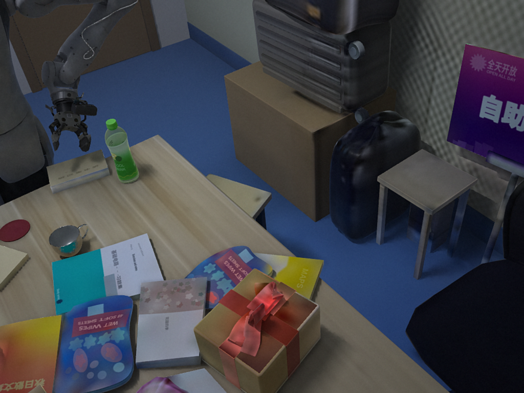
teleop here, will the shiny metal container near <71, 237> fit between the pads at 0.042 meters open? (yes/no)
No
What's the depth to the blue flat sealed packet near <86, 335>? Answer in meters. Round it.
1.2
